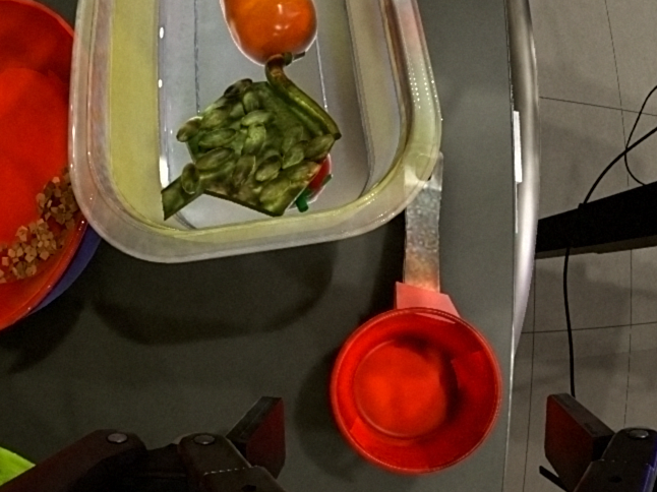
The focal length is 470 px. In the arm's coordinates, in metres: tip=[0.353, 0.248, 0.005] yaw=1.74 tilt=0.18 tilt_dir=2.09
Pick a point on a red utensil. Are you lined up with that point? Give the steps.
Red utensil: at (420, 351)
Spot straight below the gripper: (389, 383)
Offset right in the image: about 0.013 m
Offset up in the image: about 0.013 m
Image right, in the arm's axes = (cos(yaw), sin(yaw)) = (cos(1.74), sin(1.74)) = (-0.168, 0.986)
Image up, in the arm's axes = (-sin(yaw), cos(yaw)) = (-0.986, -0.168)
Move = offset right * image right + offset up * image up = 0.013 * (-0.168, 0.986) + 0.013 * (-0.986, -0.168) = (-0.015, 0.011) m
Goal = tip + move = (0.353, 0.248) + (-0.015, 0.011) = (0.338, 0.259) m
Distance to move = sqrt((-0.015)^2 + 0.011^2) = 0.019 m
Lined up (within 0.02 m)? 0.019 < 0.02, so yes
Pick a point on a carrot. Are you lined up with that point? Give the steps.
Carrot: at (274, 19)
Spot straight below the gripper: (389, 383)
Offset right in the image: about -0.052 m
Offset up in the image: about 0.145 m
Image right, in the arm's axes = (cos(yaw), sin(yaw)) = (cos(1.74), sin(1.74)) = (-0.168, 0.986)
Image up, in the arm's axes = (-sin(yaw), cos(yaw)) = (-0.986, -0.168)
Move = offset right * image right + offset up * image up = -0.052 * (-0.168, 0.986) + 0.145 * (-0.986, -0.168) = (-0.134, -0.076) m
Goal = tip + move = (0.353, 0.248) + (-0.134, -0.076) = (0.219, 0.172) m
Distance to move = sqrt((-0.134)^2 + (-0.076)^2) = 0.154 m
Lined up (within 0.02 m)? 0.154 >= 0.02, so no
